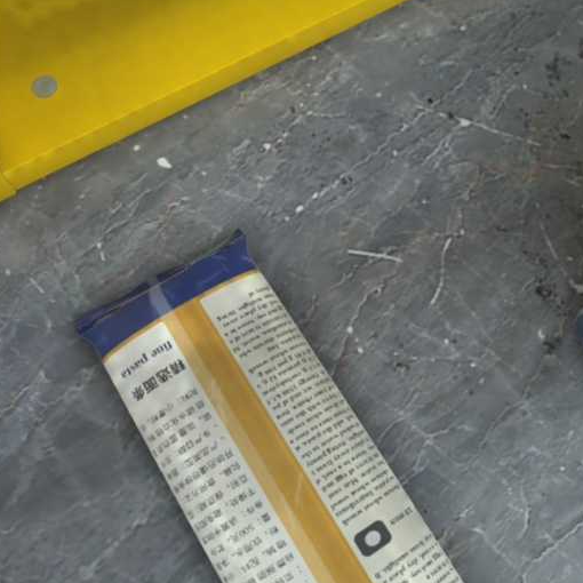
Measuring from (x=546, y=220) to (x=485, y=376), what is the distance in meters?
0.080

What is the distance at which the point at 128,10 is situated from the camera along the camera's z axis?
1.079ft

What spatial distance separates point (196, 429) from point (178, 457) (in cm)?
1.2

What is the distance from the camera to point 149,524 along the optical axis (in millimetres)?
271

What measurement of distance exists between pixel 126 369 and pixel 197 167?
0.338 ft

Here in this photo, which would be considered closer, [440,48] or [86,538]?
[86,538]

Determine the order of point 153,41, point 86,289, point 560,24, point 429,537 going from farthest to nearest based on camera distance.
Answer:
point 560,24 > point 153,41 > point 86,289 > point 429,537

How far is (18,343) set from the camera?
0.967 ft

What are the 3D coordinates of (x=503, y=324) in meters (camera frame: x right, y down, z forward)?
(0.092, 0.014, 0.297)

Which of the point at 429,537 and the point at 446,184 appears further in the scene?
the point at 446,184

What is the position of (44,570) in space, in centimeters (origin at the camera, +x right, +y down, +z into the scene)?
(-9.5, 10.7, 26.6)

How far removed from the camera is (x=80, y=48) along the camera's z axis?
1.057 feet

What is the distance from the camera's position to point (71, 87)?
31.6 cm

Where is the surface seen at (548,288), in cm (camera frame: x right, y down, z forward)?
(11.4, -0.1, 30.3)

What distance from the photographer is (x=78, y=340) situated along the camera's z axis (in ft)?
0.968

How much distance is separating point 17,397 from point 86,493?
0.162ft

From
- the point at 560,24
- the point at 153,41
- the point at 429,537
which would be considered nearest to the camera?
the point at 429,537

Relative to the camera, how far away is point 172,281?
0.278 m

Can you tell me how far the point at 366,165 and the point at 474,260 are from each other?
66 millimetres

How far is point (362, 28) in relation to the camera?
347mm

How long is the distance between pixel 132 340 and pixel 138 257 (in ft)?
0.161

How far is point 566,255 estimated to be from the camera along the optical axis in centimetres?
30.8
